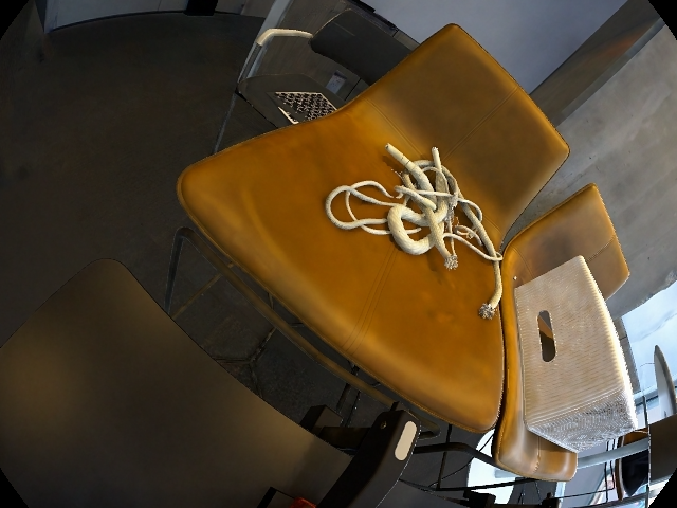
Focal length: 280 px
Q1. How far is the dark grey armchair located at (368, 42) from me, looking through this camera? Tell me briefly.
A1. Approximately 0.96 m.

Q2. Say the depth of the checkerboard calibration board located at (308, 103). Tell me briefly.
A2. Its depth is about 0.97 m.

Q3. I'd like the distance from the camera to the braided white rope located at (453, 264). Tell me briefly.
A3. 0.36 m or so.

Q4. How far are the dark grey armchair located at (368, 42) and the checkerboard calibration board located at (308, 103) from each other? Tell me briefly.
A4. Looks like 0.42 m.

Q5. What's the depth of the brown chair located at (350, 288) in this frame? Tell me briefly.
A5. The brown chair located at (350, 288) sits about 0.29 m away.

